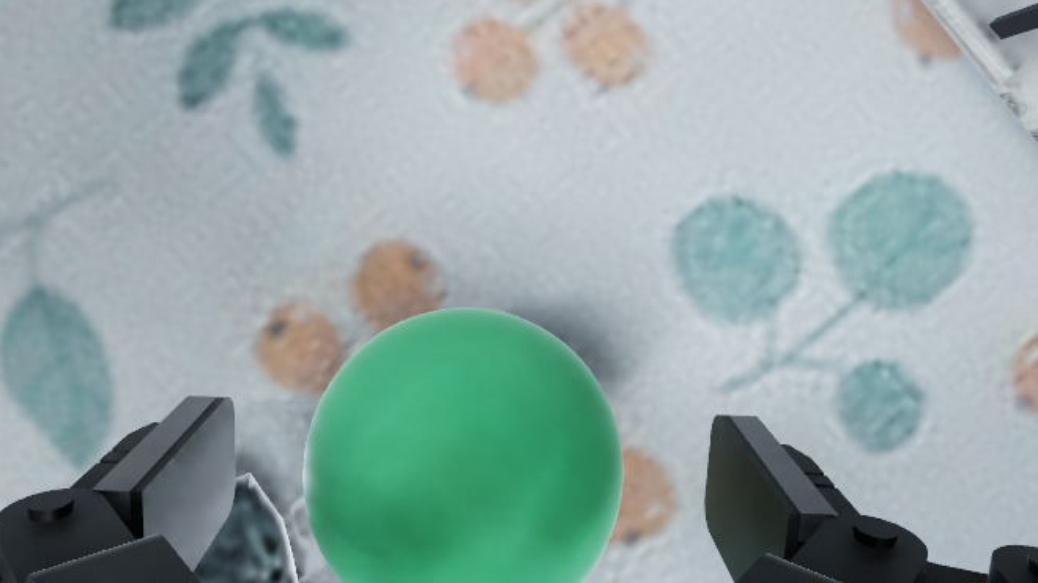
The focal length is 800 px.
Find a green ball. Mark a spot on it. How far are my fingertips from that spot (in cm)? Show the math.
Where the fingertips would meet: pixel (474, 441), depth ≈ 15.0 cm
Green ball: pixel (507, 427), depth ≈ 13.1 cm
Forward = object depth - fingertip depth = 13.1 - 15.0 = -1.9 cm
Right of the fingertips ≈ 0.6 cm
Down from the fingertips ≈ -0.7 cm
Distance = sqrt(forward^2 + right^2 + down^2) = sqrt((-1.9)^2 + 0.6^2 + (-0.7)^2) = 2.1 cm
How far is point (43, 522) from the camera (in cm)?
9.4
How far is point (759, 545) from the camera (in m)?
0.117
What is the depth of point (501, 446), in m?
0.129
